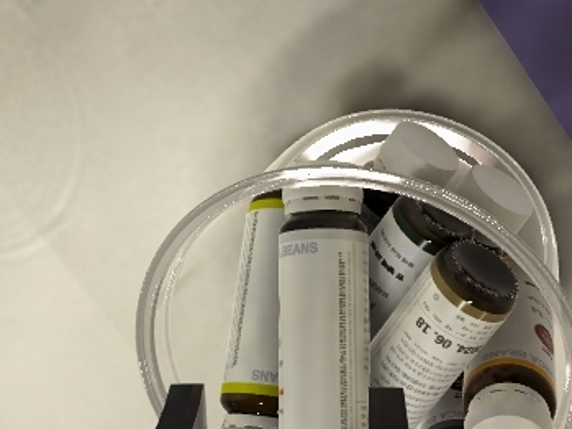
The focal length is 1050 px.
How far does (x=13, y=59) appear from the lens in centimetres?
33.8

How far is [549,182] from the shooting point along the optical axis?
305 millimetres

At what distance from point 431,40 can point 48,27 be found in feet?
0.392

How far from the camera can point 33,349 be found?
39.0 centimetres

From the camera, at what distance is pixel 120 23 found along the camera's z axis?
1.056ft

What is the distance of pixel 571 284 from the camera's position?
0.317m

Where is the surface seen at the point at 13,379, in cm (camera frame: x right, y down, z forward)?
(-10.1, 6.1, 39.9)

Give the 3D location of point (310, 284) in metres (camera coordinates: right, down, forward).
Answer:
(0.006, 0.018, 0.271)

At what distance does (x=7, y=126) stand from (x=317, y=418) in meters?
0.153

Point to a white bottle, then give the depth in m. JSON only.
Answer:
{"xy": [328, 416], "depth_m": 0.264}

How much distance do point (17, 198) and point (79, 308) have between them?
4.5 cm

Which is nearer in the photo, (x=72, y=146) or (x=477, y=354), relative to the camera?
(x=477, y=354)

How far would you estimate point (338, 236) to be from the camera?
0.897ft

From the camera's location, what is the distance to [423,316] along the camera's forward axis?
26.6 cm

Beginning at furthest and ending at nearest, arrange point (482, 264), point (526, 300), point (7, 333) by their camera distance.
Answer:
point (7, 333) > point (526, 300) > point (482, 264)

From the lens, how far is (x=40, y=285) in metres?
0.376

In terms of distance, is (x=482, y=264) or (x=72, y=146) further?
(x=72, y=146)

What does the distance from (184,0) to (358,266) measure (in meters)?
0.098
